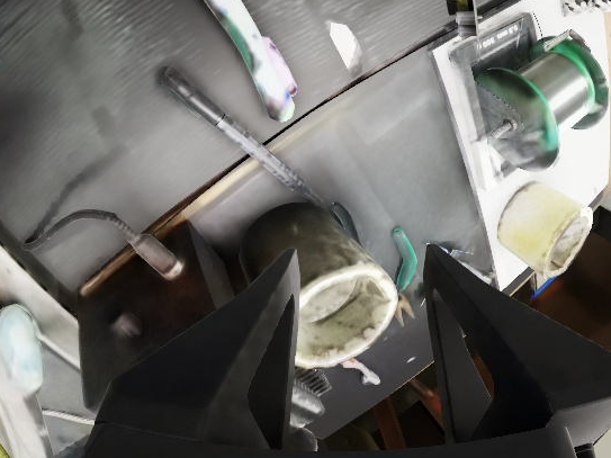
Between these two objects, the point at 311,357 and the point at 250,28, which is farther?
the point at 311,357

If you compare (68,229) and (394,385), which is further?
(394,385)

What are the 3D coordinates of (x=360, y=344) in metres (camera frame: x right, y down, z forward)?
(0.038, 0.084, 0.263)

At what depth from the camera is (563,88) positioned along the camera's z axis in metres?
0.228

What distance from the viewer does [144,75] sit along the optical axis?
0.210 meters

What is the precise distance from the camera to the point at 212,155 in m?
0.252

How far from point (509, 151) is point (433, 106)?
77 mm

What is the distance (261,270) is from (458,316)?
0.181 meters

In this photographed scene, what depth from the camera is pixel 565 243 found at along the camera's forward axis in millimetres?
379

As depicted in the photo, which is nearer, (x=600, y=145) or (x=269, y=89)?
(x=269, y=89)

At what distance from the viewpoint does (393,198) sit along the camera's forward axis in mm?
327

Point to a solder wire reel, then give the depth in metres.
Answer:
(512,90), 0.237 metres

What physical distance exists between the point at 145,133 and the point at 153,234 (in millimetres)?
76

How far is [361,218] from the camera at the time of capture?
32.5 centimetres

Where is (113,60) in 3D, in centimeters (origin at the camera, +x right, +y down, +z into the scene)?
(-12.2, -10.0, 19.7)

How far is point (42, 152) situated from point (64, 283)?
0.104m

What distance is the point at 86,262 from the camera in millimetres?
254

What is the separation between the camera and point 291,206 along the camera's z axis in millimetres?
287
